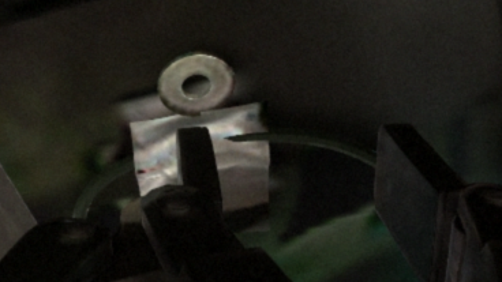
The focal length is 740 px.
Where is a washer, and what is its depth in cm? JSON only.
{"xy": [220, 87], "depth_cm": 20.2}
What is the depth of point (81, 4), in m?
0.19
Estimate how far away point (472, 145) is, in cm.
22.3
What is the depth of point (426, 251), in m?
0.14
